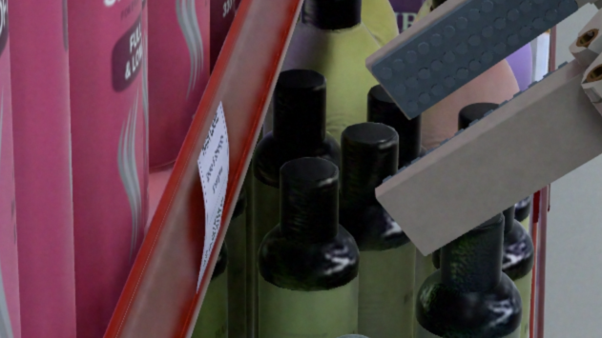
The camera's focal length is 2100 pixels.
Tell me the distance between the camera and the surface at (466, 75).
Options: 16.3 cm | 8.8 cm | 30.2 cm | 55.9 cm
55.9 cm
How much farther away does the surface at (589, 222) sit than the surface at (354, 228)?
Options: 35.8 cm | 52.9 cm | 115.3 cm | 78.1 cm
115.3 cm
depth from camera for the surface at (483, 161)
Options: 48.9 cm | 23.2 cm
48.9 cm
